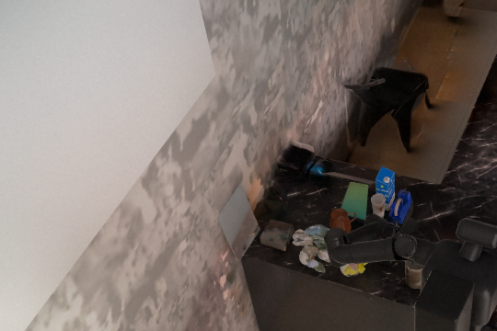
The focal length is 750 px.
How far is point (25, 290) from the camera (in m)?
2.331
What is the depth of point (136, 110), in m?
2.649
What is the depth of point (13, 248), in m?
2.238
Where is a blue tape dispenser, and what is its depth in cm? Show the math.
Position in the image: (406, 200)
Opposite edges: (393, 222), (407, 191)
Size in pixels = √((407 - 393)² + (222 - 191)²) = 34 px
True size ≈ 16.9 cm
Depth = focal length × true size / size in pixels = 750 × 16.9 / 34 = 372.8 cm
